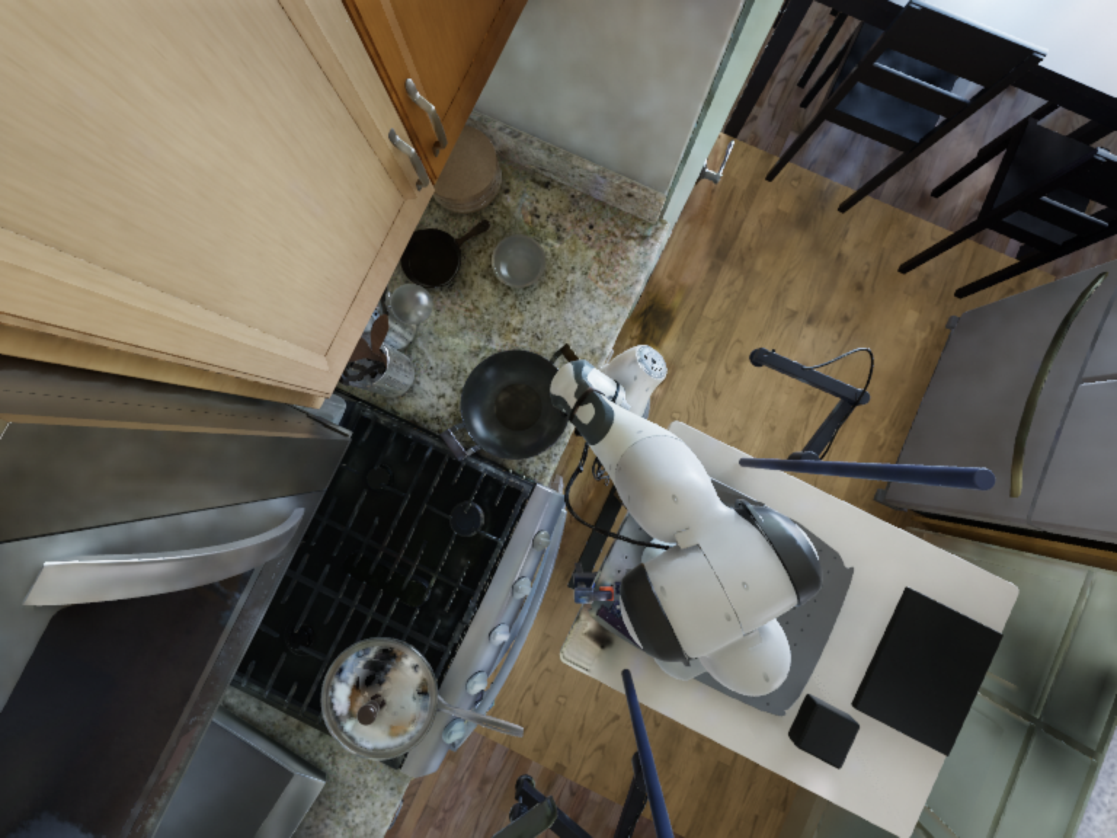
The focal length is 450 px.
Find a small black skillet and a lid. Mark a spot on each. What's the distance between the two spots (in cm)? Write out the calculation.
Small black skillet: pixel (434, 256), depth: about 117.5 cm
Lid: pixel (389, 719), depth: about 98.4 cm
Difference in the image plane: about 108.9 cm
Depth difference = 117.5 - 98.4 = 19.1 cm
Distance = sqrt(difference in the image plane^2 + depth difference^2) = sqrt(108.9^2 + 19.1^2) = 110.6 cm
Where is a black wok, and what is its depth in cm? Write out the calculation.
Position in the image: (492, 400)
Edges: (508, 350), (510, 459)
Apparent span = sqrt((510 - 508)^2 + (459 - 350)^2) = 109 px
Physical span: about 26.8 cm
Distance = focal length * physical span / apparent span = 450 * 26.8 / 109 = 110.6 cm
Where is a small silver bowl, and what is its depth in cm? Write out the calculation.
Position in the image: (515, 264)
Edges: (491, 261), (545, 261)
Apparent span = 545 - 491 = 54 px
Physical span: about 13.6 cm
Distance = focal length * physical span / apparent span = 450 * 13.6 / 54 = 113.3 cm
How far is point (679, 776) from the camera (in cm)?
194.9
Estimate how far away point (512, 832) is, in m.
0.709
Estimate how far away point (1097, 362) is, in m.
1.347
